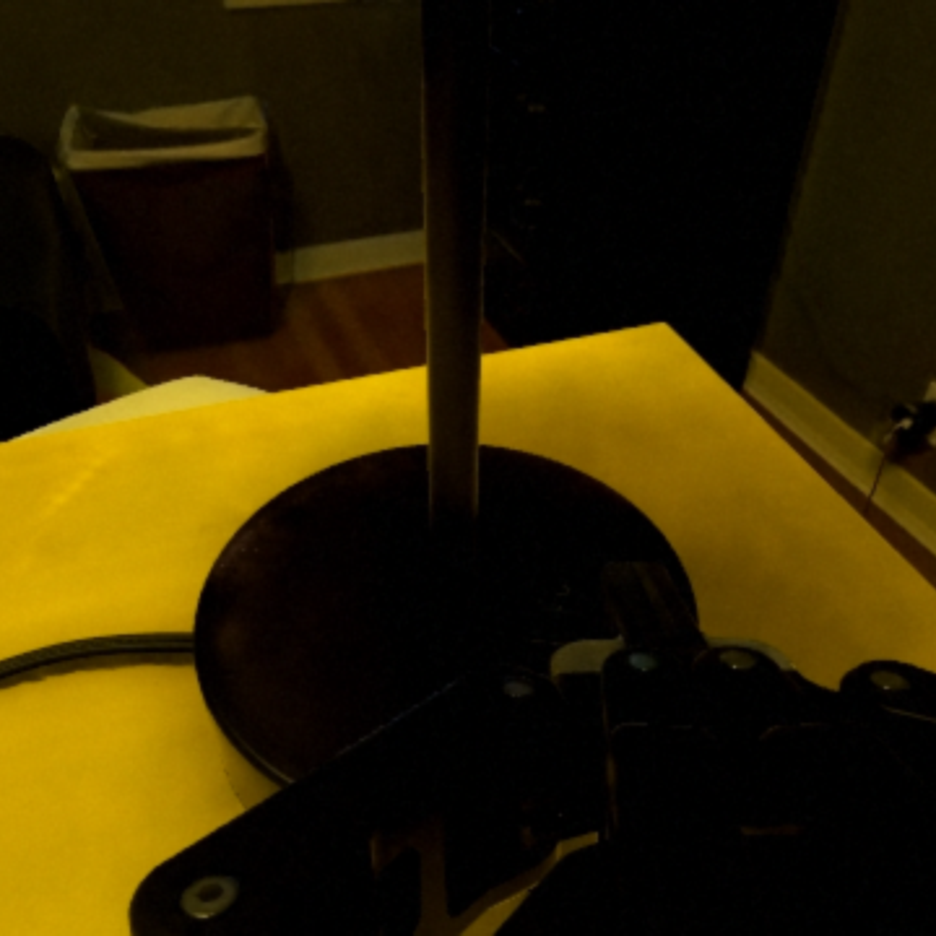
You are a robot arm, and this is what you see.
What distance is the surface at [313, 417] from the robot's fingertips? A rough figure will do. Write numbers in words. Eighteen centimetres.
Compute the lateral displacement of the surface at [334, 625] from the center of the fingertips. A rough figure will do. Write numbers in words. Left six centimetres.
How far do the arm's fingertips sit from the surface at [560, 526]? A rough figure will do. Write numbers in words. Six centimetres.
